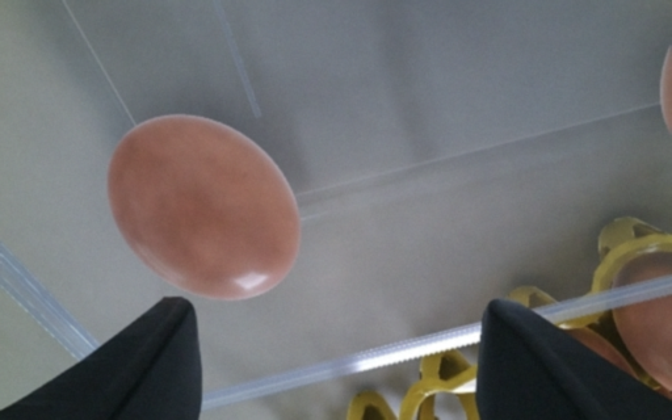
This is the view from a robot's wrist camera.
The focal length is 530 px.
viewer distance to the point at x=17, y=398:
9.0 in
true distance the point at x=17, y=398 to the brown egg @ x=173, y=206:
6.7 in
the point at x=565, y=372–the point at x=190, y=309 distance:
2.3 in
camera range to the brown egg @ x=173, y=206:
4.7 in
point-to-point distance the point at x=124, y=227–the point at x=141, y=370:
2.5 in
the point at x=141, y=370 depth (from camera):
2.7 in
